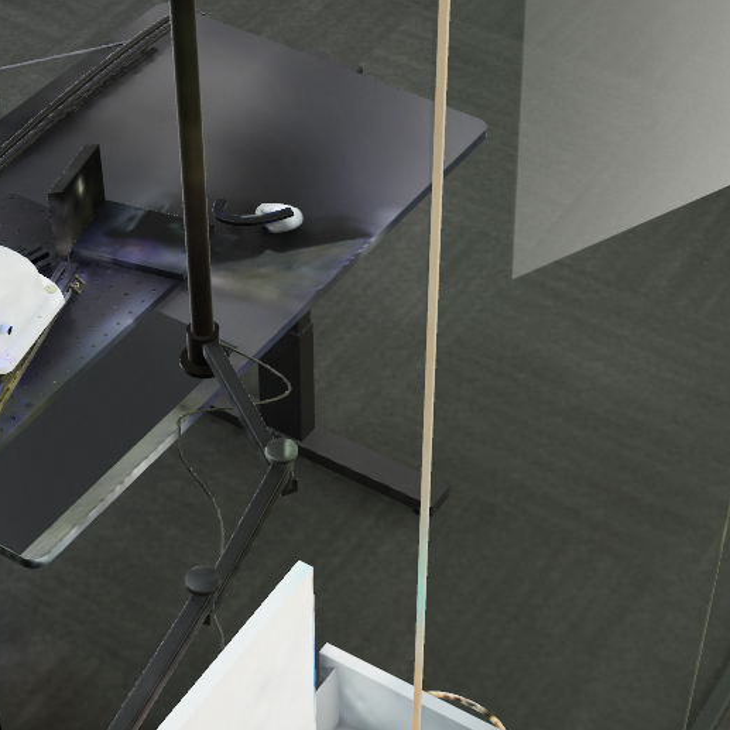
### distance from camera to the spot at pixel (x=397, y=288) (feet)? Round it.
~12 feet

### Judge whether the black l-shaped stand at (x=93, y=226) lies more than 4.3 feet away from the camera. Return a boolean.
true

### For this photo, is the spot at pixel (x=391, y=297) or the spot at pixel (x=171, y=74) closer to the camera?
the spot at pixel (x=171, y=74)

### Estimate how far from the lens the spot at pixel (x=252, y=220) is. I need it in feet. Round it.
~8 feet

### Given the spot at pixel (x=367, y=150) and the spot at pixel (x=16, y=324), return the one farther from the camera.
the spot at pixel (x=367, y=150)

